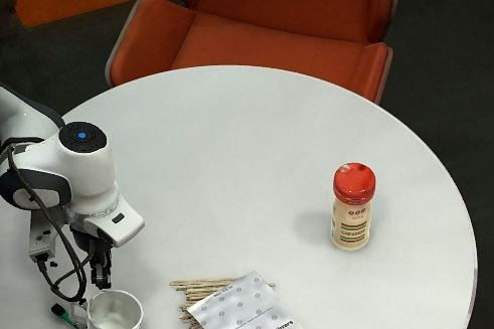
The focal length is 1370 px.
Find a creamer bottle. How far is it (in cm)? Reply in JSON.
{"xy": [354, 232], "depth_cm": 248.5}
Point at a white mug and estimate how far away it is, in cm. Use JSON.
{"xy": [117, 318], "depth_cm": 238.7}
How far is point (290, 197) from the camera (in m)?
2.60
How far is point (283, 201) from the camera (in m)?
2.59
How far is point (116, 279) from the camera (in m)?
2.47
